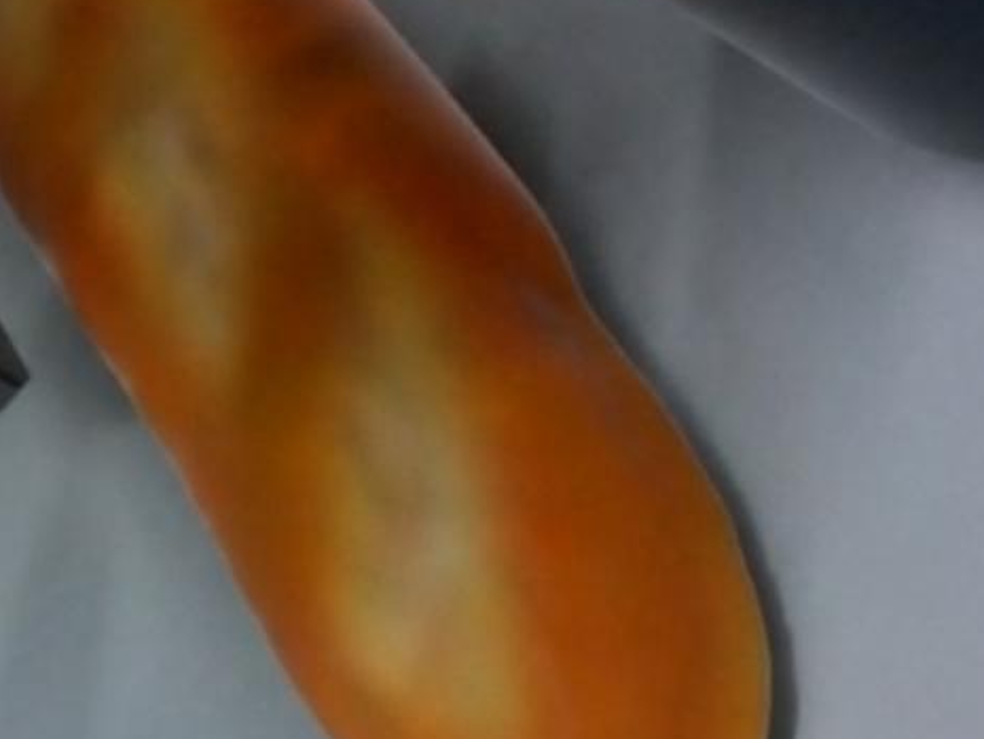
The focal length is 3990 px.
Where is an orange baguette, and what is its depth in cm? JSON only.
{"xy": [208, 259], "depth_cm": 55.2}
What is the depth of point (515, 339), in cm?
52.3
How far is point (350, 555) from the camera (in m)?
0.516
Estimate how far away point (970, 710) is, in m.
0.475
